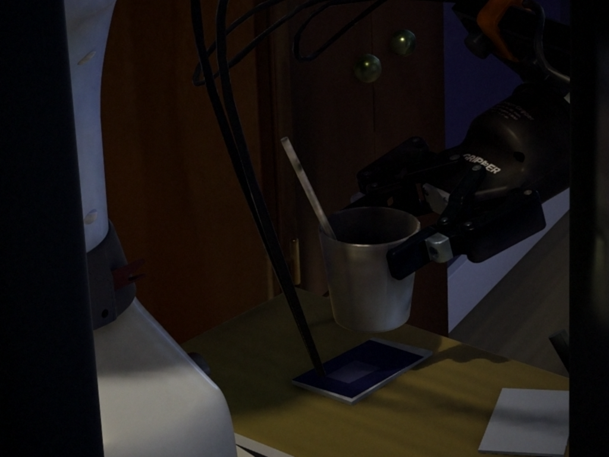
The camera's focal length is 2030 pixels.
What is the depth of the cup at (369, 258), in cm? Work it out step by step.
Real size ≈ 8.9 cm
Edge pixels: (369, 206), (369, 332)
Size in pixels = 332 - 206 = 126 px
Distance from the camera = focal length * real size / size in pixels = 2030 * 8.9 / 126 = 143.4 cm
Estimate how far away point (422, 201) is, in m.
1.406
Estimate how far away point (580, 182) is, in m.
1.140
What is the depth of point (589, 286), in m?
1.160
